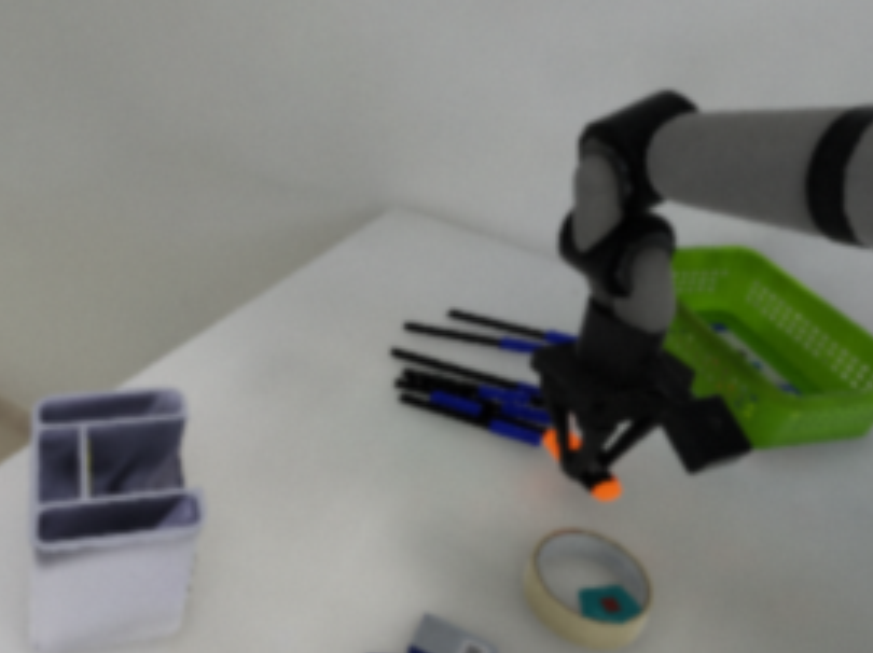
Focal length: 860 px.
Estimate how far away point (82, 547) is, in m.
0.488
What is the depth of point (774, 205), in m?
0.409
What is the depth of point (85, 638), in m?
0.535
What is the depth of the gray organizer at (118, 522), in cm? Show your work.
Actual size ≈ 16.4 cm
Edges: (118, 391), (118, 642)
Apparent size = 642 - 391 = 251 px
Depth = focal length × actual size / apparent size = 860 × 16.4 / 251 = 56.2 cm
